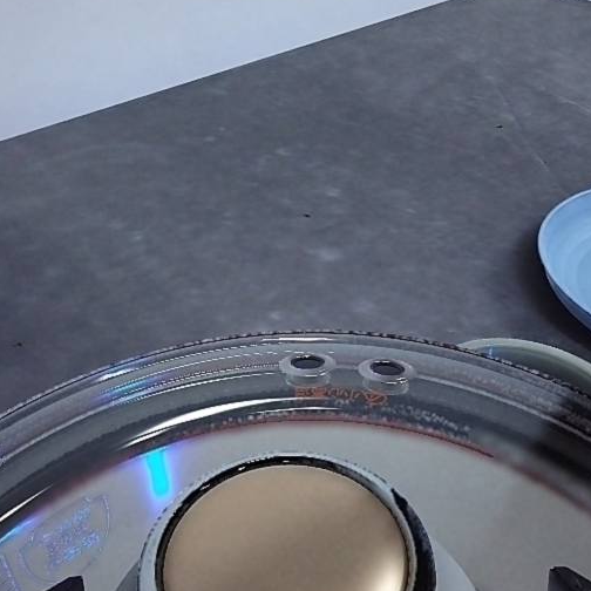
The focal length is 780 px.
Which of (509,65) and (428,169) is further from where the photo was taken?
(509,65)

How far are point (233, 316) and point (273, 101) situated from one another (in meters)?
0.334

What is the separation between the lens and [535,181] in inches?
23.92

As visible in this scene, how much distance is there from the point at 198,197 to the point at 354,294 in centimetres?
17.3

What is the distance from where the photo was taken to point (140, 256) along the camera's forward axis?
1.770 ft

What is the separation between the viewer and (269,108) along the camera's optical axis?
0.737m

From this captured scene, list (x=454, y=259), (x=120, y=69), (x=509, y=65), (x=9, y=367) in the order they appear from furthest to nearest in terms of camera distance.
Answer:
1. (x=509, y=65)
2. (x=120, y=69)
3. (x=454, y=259)
4. (x=9, y=367)

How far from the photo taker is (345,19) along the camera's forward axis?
90.6 cm

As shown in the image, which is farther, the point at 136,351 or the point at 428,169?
the point at 428,169

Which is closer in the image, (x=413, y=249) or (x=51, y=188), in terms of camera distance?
(x=413, y=249)

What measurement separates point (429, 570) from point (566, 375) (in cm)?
16.0

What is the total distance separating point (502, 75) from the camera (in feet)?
2.574

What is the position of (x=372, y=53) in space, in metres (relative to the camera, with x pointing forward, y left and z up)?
(0.848, -0.082, 0.260)

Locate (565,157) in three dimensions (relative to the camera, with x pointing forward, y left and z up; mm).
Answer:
(638, -219, 112)

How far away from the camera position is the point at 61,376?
441 mm

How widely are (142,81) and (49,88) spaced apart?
0.313 ft

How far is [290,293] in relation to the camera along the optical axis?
49.8cm

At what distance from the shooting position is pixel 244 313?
483 millimetres

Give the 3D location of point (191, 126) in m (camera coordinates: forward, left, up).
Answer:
(0.711, 0.094, 0.153)

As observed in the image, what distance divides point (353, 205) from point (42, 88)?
32.0cm

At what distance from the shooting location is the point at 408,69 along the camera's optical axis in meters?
0.806

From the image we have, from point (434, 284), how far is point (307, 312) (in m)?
0.086

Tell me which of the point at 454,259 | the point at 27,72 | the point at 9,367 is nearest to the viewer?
the point at 9,367
